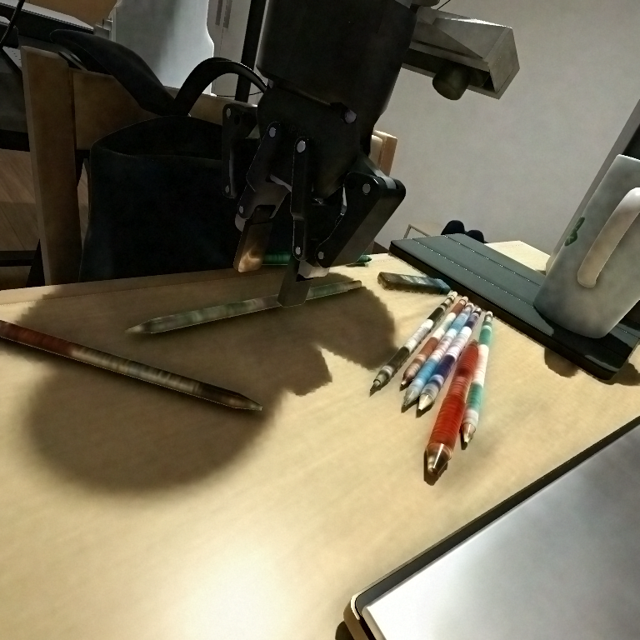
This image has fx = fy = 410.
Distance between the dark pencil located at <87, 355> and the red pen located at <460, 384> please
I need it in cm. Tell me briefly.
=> Roughly 21.1 cm.
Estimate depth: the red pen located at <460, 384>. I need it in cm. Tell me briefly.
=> Approximately 26.2 cm.
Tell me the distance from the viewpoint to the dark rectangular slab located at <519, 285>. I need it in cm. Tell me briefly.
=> It's about 47.4 cm away.
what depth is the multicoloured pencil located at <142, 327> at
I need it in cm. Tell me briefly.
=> 22.9 cm.
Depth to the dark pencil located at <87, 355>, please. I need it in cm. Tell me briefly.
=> Maybe 19.9 cm.
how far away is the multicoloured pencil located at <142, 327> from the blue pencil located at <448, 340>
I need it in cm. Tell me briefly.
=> It's about 21.5 cm.
